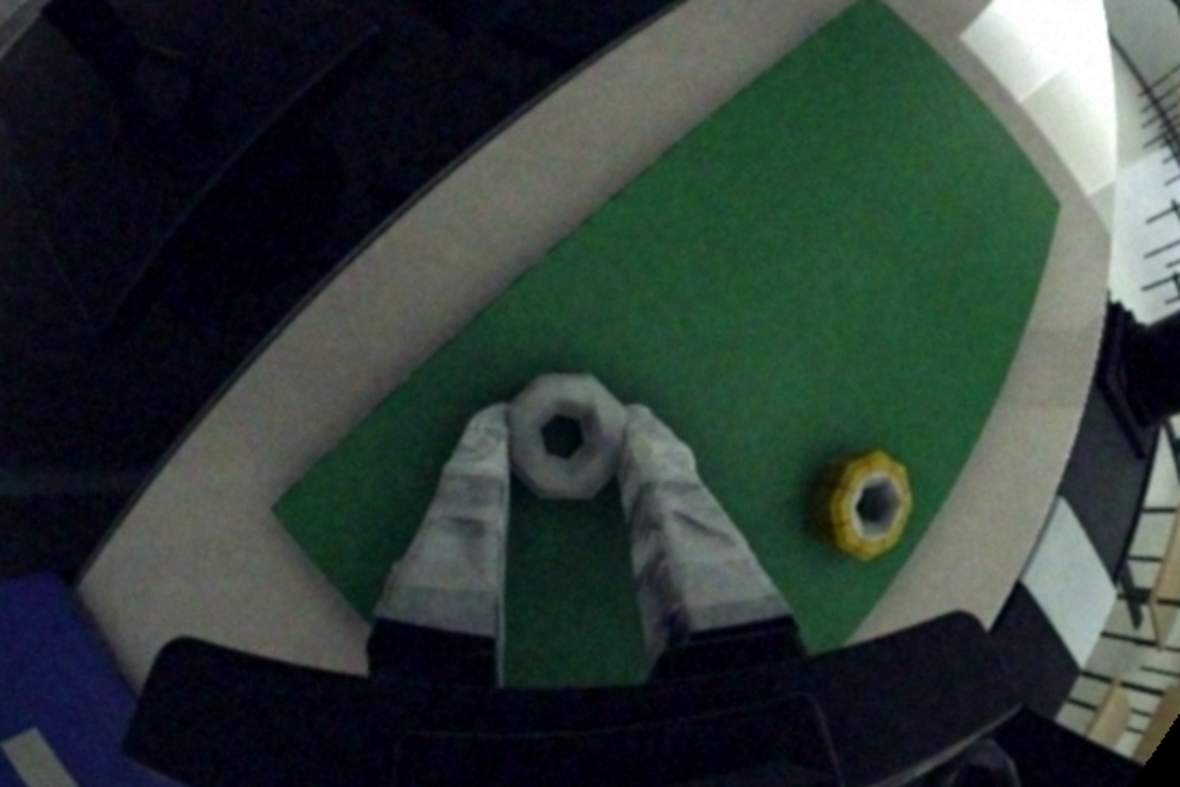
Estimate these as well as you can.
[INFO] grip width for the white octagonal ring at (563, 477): 2.5 cm
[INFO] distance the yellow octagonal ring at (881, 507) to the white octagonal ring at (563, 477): 9.1 cm
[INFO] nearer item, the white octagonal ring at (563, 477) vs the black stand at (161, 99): the white octagonal ring
